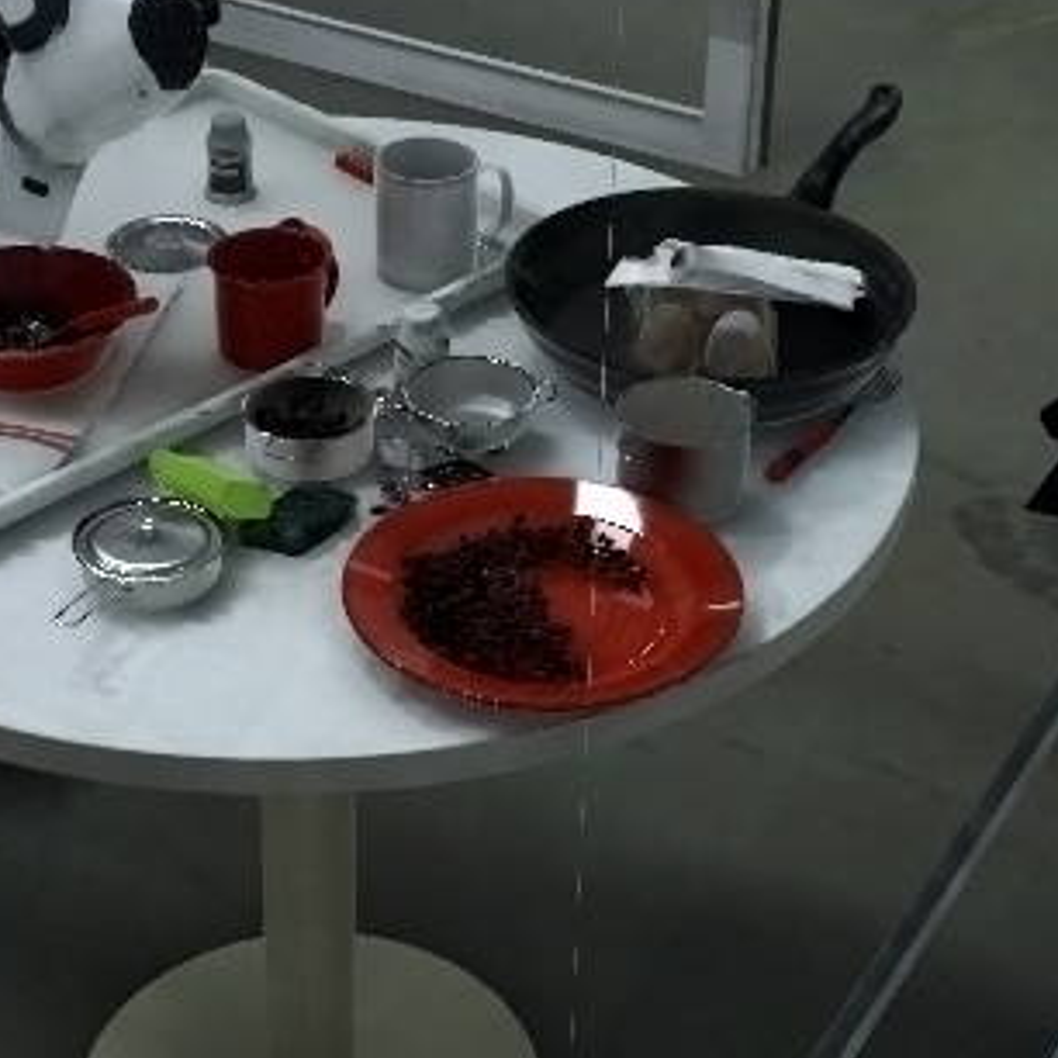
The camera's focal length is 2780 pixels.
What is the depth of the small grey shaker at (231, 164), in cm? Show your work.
Actual size ≈ 8.0 cm
Edges: (231, 110), (231, 206)
Size in the image = 206 - 110 = 96 px
Distance from the camera = focal length · actual size / size in the image = 2780 · 8.0 / 96 = 231.7 cm
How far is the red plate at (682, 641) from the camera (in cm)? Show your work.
Actual size ≈ 25.9 cm
Edges: (342, 594), (746, 594)
Size in the image = 746 - 342 = 404 px
Distance from the camera = focal length · actual size / size in the image = 2780 · 25.9 / 404 = 178.2 cm
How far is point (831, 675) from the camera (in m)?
2.980
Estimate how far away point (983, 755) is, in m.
2.869
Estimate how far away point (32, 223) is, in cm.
188.3
